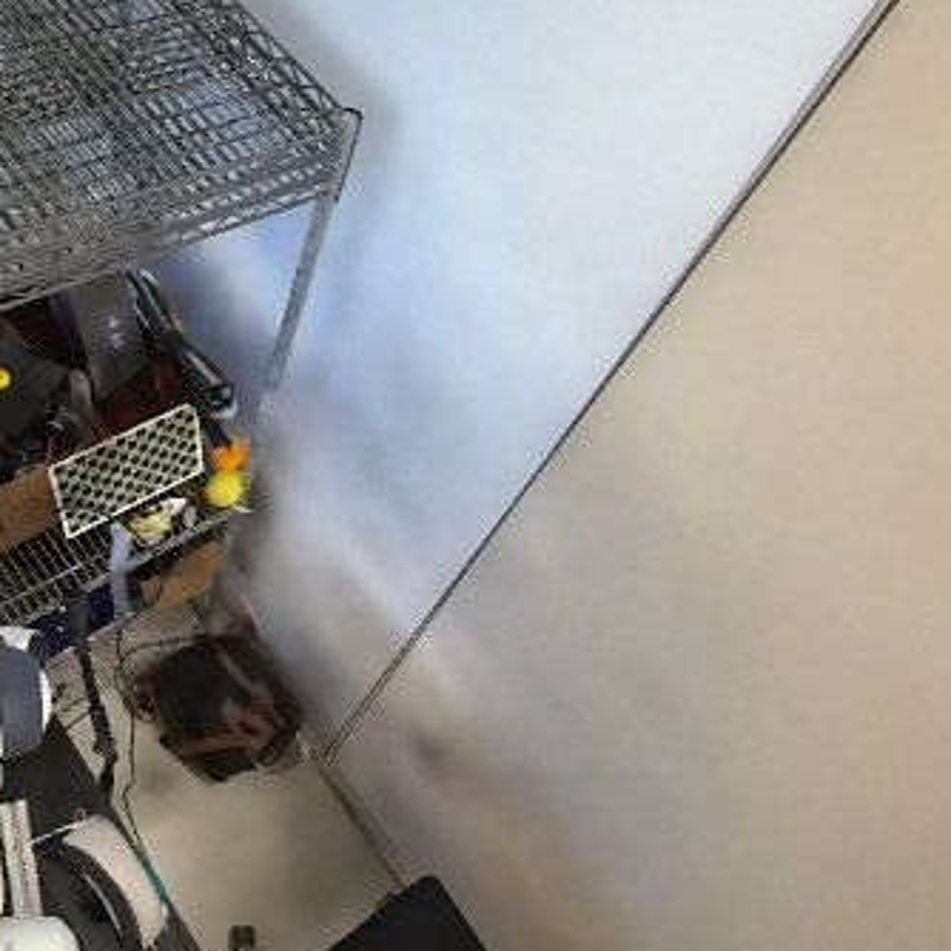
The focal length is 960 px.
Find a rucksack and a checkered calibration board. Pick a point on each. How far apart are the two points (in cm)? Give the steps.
Rucksack: at (240, 713), depth ≈ 225.6 cm
Checkered calibration board: at (112, 479), depth ≈ 175.3 cm
Gap in the image plane ≈ 56.9 cm
Depth gap = 225.6 − 175.3 = 50.3 cm
Straight-line distance = √(gap in the image plane² + depth gap²) = √(56.9² + 50.3²) = 75.9 cm
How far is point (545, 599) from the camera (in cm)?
148.3
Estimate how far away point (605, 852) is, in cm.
165.6
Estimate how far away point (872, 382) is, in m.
0.936
